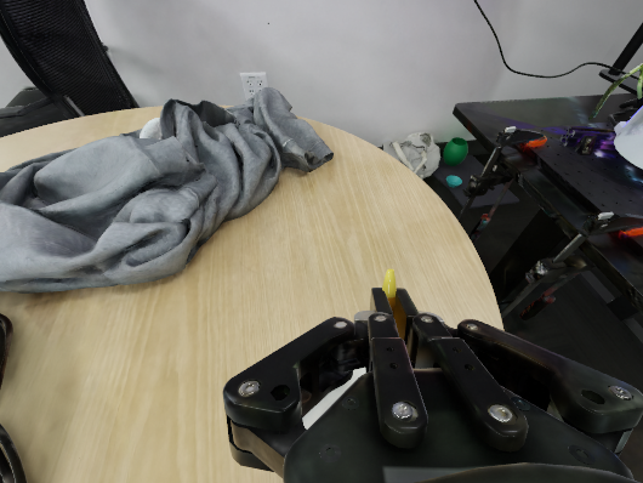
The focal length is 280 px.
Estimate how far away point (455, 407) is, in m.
0.081
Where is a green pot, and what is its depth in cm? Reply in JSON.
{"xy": [457, 154], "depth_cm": 173.5}
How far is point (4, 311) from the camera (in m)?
0.311
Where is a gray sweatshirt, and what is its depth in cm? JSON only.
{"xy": [26, 214], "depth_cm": 29.7}
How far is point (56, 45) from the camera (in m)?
0.784
